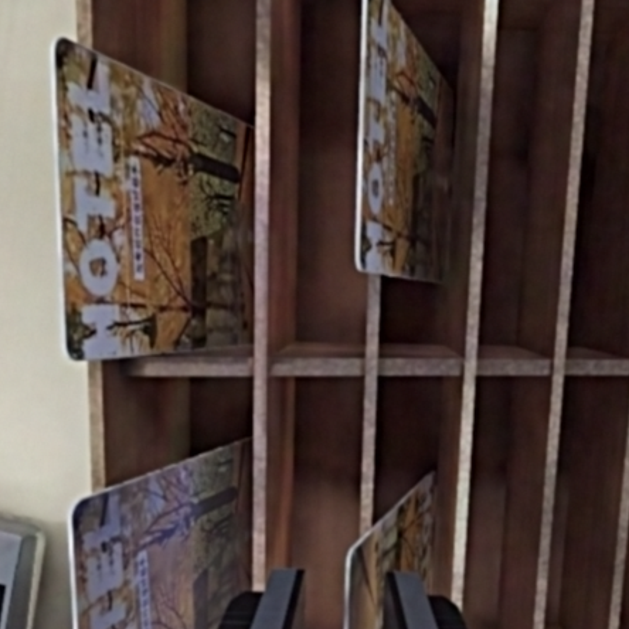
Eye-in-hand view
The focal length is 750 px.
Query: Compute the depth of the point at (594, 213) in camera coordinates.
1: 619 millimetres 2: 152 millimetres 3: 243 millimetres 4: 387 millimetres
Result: 3
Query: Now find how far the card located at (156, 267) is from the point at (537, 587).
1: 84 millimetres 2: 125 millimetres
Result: 2
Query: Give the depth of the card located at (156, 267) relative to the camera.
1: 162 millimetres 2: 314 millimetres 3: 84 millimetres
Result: 1
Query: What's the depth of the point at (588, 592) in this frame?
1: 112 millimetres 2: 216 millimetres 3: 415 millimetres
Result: 2
